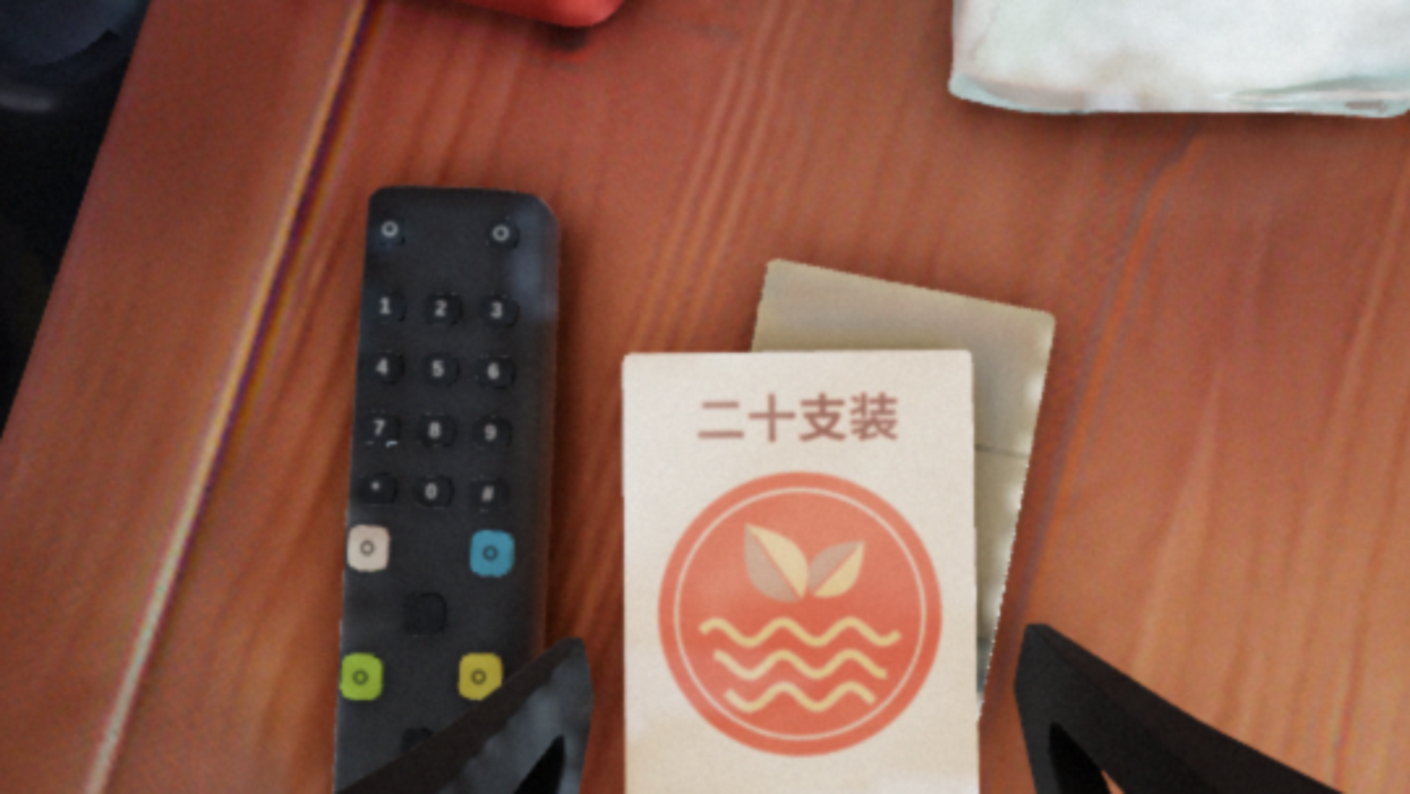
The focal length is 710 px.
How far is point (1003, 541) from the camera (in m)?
0.12
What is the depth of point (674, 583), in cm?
11.1
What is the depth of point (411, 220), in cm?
13.5
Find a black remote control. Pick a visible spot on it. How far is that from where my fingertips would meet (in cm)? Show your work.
Where the fingertips would meet: pixel (801, 662), depth ≈ 11.4 cm
Black remote control: pixel (466, 343), depth ≈ 13.4 cm
Ahead = object depth - fingertip depth = 13.4 - 11.4 = 2.0 cm
Right of the fingertips ≈ -6.3 cm
Down from the fingertips ≈ -5.5 cm
Distance = sqrt(ahead^2 + right^2 + down^2) = sqrt(2.0^2 + (-6.3)^2 + (-5.5)^2) = 8.6 cm
